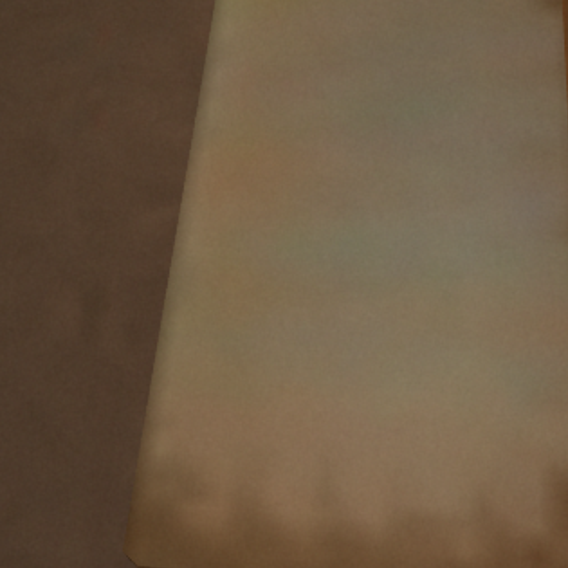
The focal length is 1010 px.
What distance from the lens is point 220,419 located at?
0.121 feet

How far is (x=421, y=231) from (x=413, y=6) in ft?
0.04

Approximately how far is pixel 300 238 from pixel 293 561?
1.3cm

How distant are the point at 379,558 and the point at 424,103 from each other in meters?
0.02

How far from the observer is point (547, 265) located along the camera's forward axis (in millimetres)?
38

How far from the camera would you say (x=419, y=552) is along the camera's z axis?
0.03 metres

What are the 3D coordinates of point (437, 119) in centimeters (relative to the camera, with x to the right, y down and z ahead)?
(0.7, -0.7, 4.3)

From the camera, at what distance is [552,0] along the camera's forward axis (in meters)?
0.05

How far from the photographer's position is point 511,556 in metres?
0.03

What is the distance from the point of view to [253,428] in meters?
0.04

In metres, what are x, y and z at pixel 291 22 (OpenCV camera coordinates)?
(0.000, -0.012, 0.047)

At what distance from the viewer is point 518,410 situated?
3.5 centimetres

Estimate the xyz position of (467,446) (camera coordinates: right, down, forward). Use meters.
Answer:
(0.006, 0.006, 0.035)

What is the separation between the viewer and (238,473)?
0.117ft

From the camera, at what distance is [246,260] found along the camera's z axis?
0.133 feet
